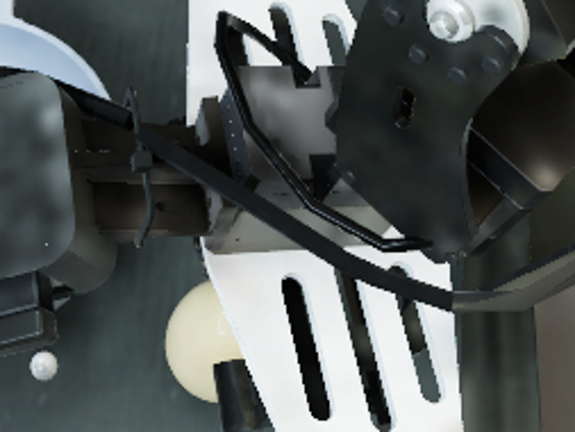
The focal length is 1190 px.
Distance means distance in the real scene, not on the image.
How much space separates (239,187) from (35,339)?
0.055 meters

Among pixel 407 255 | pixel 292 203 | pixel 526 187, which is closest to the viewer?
pixel 526 187

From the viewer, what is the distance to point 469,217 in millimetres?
236

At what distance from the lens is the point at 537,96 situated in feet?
0.806

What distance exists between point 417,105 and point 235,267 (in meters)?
0.091

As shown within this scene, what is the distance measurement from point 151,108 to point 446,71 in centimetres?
28.2

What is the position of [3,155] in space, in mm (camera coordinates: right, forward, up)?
(-63, 263, 13)

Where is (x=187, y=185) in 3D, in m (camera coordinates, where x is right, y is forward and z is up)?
(-0.024, 0.281, 0.007)

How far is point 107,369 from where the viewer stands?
0.438 meters

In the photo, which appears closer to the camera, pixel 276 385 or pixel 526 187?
pixel 526 187

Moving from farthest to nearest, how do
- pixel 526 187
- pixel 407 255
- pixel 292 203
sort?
pixel 407 255 → pixel 292 203 → pixel 526 187

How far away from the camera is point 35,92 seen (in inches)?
10.48

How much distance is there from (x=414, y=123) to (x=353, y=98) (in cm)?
1.4

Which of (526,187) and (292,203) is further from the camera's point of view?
(292,203)

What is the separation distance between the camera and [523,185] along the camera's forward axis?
23.8cm

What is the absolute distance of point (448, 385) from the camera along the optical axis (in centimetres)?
30.3

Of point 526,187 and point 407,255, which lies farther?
point 407,255

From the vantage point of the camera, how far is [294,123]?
0.876 ft

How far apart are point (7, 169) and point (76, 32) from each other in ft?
0.790

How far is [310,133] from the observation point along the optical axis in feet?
0.876

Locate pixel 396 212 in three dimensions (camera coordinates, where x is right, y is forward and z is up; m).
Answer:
(0.023, 0.249, 0.001)

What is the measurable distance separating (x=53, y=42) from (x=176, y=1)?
0.086 metres

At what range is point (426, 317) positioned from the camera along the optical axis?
1.012 ft
